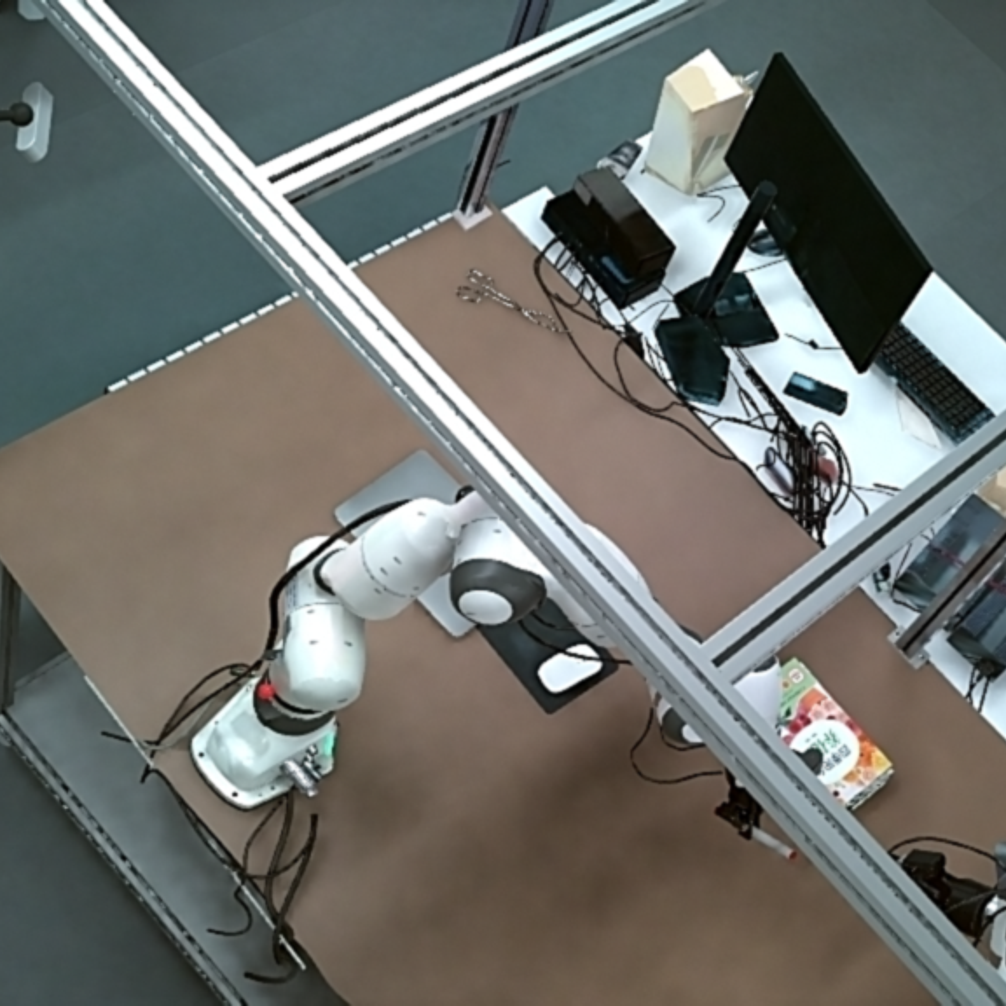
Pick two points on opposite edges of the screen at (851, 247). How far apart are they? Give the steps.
True span ≈ 35.3 cm
Opposite edges: (745, 196), (924, 282)
Apparent span = √((924 - 745)² + (282 - 196)²) = 199 px
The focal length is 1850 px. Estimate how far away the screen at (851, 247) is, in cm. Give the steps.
Distance = focal length · true span / apparent span = 1850 · 35.3 / 199 = 328.2 cm
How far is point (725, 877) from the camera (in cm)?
293.4
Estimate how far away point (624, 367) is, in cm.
342.8
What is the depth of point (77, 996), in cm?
327.1
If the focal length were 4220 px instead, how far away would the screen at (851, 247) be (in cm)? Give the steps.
Distance = focal length · true span / apparent span = 4220 · 35.3 / 199 = 748.6 cm
